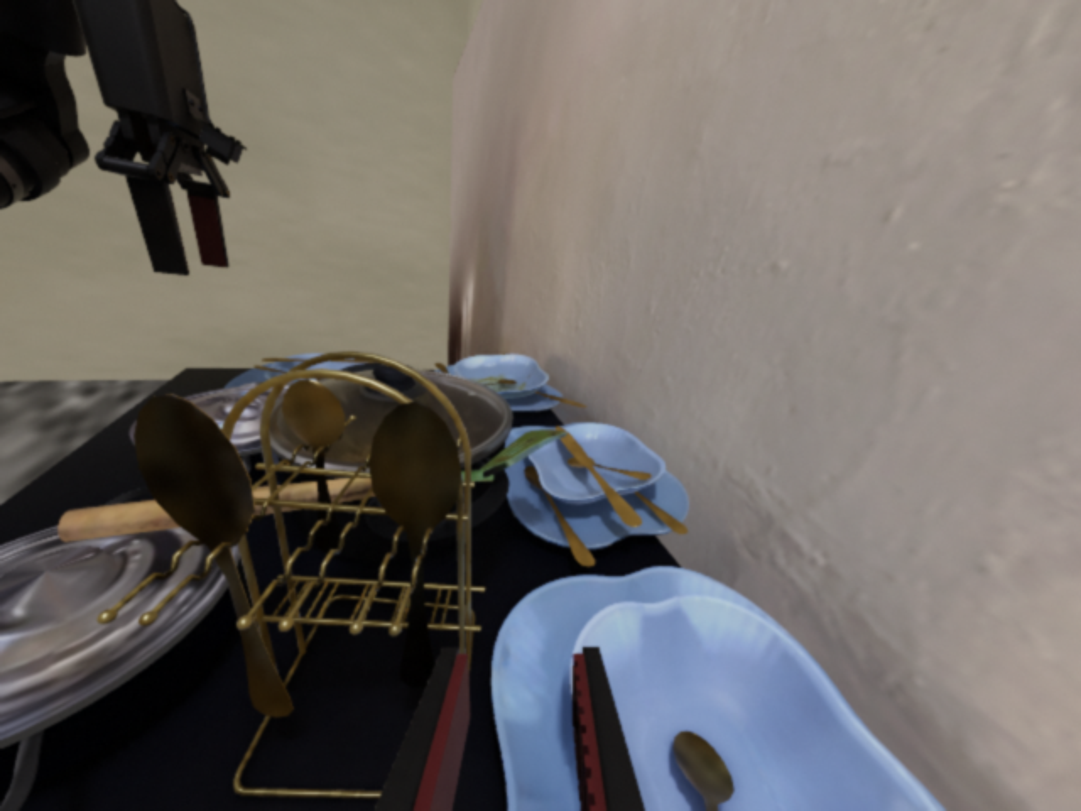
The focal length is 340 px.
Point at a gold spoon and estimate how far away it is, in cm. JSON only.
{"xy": [688, 745], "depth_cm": 21.3}
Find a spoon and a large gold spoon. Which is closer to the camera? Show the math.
Spoon: at (306, 402), depth ~ 18.2 cm
Large gold spoon: at (222, 507), depth ~ 12.7 cm
Comparison: 12.7 < 18.2
Answer: large gold spoon
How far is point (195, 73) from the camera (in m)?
0.319
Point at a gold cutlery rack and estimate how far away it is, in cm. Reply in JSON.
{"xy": [296, 620], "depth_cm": 18.5}
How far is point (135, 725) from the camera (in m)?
0.189
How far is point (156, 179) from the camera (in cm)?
27.3
